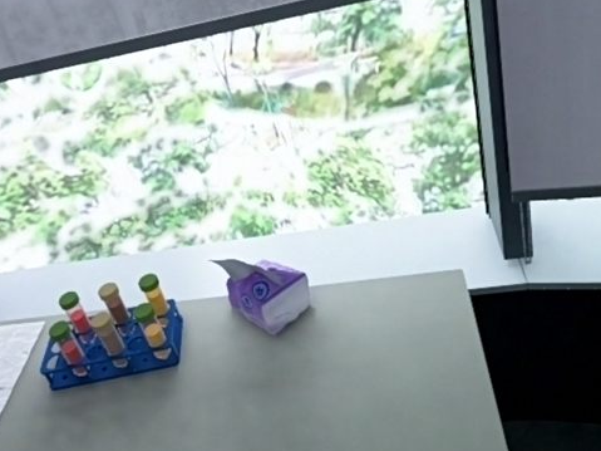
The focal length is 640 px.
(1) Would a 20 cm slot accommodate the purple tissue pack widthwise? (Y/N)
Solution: Y
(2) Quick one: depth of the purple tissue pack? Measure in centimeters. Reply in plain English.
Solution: From the lens, the purple tissue pack is about 102.8 cm away.
